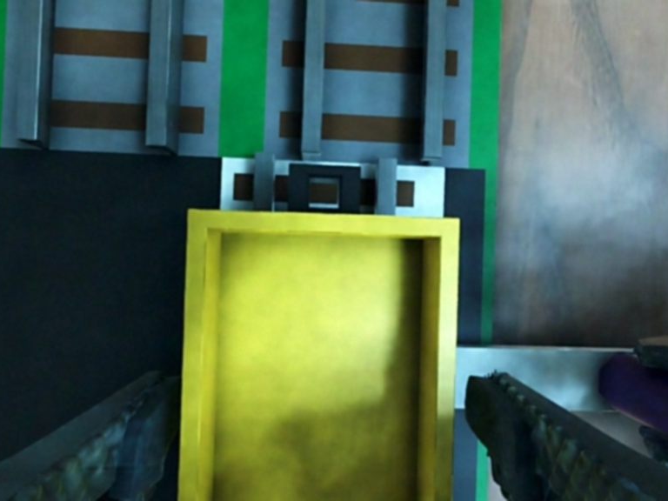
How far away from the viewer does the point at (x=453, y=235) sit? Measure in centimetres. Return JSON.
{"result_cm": 7.8}

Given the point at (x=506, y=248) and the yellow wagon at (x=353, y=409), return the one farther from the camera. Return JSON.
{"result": "point at (x=506, y=248)"}

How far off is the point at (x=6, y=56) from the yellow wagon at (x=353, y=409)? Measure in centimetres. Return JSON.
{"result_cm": 15.4}

